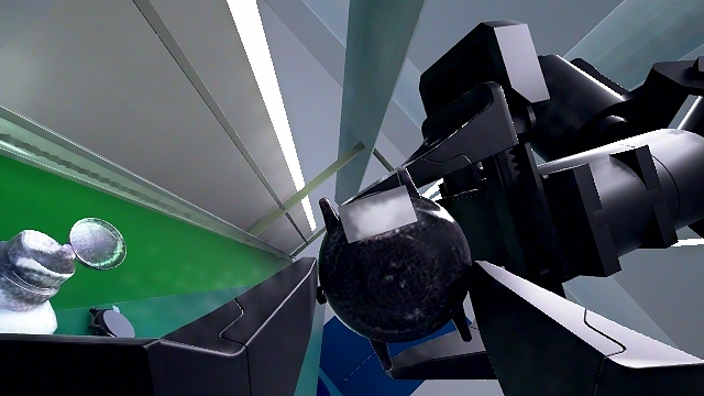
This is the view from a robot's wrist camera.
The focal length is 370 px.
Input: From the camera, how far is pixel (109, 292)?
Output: 441 mm
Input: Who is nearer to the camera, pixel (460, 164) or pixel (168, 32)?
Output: pixel (460, 164)
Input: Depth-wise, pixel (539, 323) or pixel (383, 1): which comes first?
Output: pixel (539, 323)
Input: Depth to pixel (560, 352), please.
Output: 66 mm
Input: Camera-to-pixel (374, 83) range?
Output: 1422 mm
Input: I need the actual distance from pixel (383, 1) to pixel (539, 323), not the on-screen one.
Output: 1123 mm
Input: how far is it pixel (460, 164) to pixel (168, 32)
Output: 533 mm
